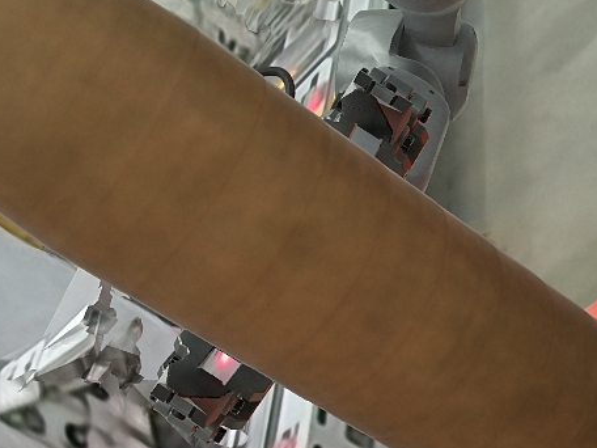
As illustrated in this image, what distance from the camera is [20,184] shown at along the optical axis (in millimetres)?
227

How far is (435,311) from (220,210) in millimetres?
64

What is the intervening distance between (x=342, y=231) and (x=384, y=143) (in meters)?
0.102

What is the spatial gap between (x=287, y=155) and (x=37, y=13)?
6.6cm

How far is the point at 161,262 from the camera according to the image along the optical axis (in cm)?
23.6

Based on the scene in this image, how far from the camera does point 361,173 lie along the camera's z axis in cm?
25.4

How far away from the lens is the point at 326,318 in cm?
24.6

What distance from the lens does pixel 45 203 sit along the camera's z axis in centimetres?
23.0

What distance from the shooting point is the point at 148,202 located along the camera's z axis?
0.748 ft

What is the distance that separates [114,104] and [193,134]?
0.063ft

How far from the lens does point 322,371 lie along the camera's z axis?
0.256m

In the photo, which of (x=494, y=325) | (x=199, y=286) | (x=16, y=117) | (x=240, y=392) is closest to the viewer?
(x=16, y=117)

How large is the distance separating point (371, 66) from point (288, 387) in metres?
0.547

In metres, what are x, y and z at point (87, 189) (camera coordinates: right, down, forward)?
(-0.048, -0.008, 0.226)

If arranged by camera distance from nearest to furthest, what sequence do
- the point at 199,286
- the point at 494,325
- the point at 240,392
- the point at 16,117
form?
the point at 16,117
the point at 199,286
the point at 494,325
the point at 240,392

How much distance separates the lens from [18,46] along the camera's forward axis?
0.216 m

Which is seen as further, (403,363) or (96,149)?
(403,363)

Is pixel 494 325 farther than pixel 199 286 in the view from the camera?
Yes

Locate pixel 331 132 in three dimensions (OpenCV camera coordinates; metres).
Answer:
(0.009, -0.024, 0.259)

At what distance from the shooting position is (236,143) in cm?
23.3

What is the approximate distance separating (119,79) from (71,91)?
0.44 inches

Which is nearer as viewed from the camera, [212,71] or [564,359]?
[212,71]

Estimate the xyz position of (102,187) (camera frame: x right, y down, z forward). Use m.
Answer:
(-0.045, -0.008, 0.225)
